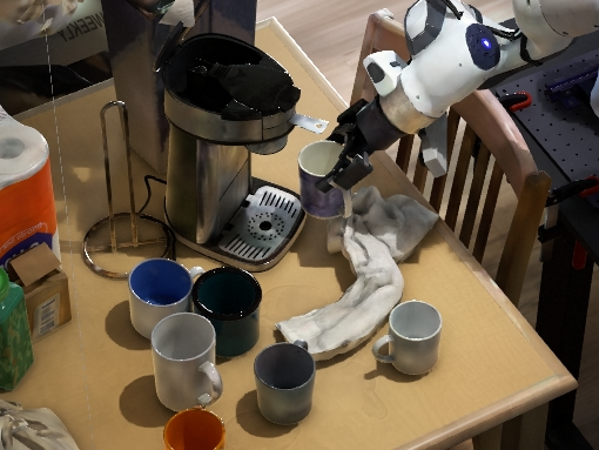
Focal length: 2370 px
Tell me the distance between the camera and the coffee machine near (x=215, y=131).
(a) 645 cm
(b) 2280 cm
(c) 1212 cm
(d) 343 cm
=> d
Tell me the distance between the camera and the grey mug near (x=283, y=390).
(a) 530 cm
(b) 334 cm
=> b
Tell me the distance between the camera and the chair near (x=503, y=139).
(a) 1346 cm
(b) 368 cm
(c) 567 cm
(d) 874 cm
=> b
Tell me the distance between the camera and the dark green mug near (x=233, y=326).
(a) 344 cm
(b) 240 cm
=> a
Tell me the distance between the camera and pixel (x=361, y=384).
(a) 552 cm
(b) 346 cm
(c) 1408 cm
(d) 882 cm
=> b
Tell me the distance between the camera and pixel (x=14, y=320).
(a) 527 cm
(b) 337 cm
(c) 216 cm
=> b
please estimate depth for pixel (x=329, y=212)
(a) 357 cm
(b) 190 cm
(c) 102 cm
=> a
